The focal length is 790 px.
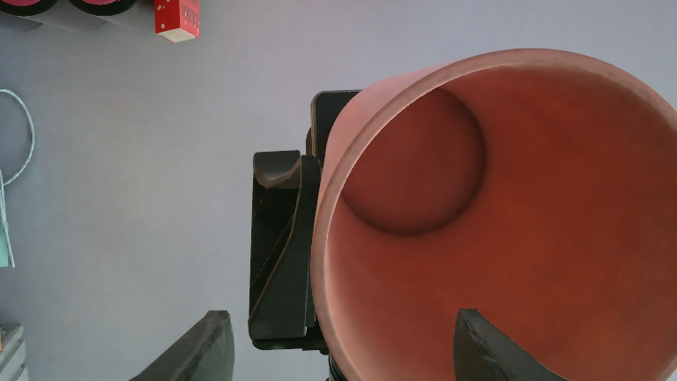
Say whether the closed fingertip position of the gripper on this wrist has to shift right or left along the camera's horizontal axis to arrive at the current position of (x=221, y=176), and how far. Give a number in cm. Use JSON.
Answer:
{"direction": "left", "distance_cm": 12.6}

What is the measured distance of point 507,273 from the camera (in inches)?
9.54

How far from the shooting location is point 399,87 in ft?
0.548

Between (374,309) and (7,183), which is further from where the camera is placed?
(7,183)

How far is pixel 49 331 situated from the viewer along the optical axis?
87.7cm

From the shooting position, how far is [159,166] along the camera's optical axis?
2.767 ft

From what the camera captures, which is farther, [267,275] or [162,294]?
[162,294]

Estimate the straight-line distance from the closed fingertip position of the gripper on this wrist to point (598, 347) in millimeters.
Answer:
80

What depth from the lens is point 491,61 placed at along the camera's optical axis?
15.5cm

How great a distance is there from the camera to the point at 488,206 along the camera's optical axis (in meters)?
0.277

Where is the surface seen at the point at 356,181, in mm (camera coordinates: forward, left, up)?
(286, -7, 3)

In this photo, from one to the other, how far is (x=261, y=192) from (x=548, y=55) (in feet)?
0.706

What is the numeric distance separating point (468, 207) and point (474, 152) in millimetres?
20

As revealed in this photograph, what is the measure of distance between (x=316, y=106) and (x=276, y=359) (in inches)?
22.21

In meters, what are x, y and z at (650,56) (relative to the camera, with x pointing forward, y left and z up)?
(0.862, -0.339, 0.145)

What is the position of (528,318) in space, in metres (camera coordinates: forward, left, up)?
(0.218, -0.052, -0.035)

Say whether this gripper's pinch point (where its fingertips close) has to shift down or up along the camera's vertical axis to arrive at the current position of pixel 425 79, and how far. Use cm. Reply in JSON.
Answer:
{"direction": "up", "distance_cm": 4.3}

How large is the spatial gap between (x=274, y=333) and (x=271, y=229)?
0.054 meters

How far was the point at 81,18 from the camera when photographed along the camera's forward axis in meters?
0.693

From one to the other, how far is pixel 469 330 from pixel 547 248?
108 millimetres

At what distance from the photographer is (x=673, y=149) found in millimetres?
168

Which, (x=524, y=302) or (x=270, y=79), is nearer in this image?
(x=524, y=302)

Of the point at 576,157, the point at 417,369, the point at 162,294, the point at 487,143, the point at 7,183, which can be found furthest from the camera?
the point at 162,294

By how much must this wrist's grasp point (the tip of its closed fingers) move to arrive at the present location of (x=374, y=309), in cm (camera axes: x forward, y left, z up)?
(6.9, -0.9, -1.1)

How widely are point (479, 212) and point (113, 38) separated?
0.618 meters

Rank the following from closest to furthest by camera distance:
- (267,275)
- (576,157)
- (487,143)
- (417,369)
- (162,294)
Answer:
(417,369) → (576,157) → (487,143) → (267,275) → (162,294)

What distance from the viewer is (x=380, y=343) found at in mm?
196
